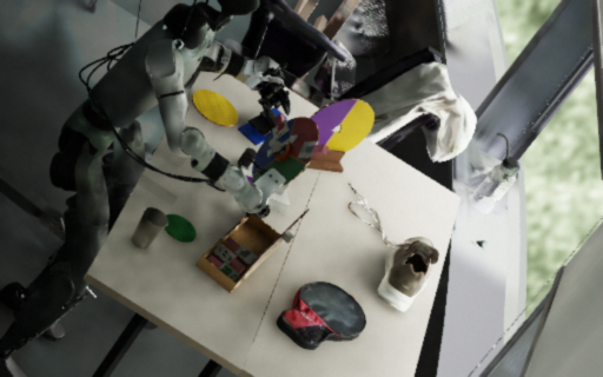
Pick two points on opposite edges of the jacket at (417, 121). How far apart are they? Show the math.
Real size: about 28.0 cm
Edges: (394, 79), (439, 161)
Apparent size = sqrt((439 - 394)^2 + (161 - 79)^2) = 94 px
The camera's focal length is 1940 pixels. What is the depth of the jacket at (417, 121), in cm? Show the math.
Depth = focal length * real size / apparent size = 1940 * 28.0 / 94 = 577.9 cm
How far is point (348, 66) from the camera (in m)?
5.980
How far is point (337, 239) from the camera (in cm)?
477.6
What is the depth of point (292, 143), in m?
4.664
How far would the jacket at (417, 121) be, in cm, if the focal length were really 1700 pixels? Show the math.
Depth = focal length * real size / apparent size = 1700 * 28.0 / 94 = 506.4 cm
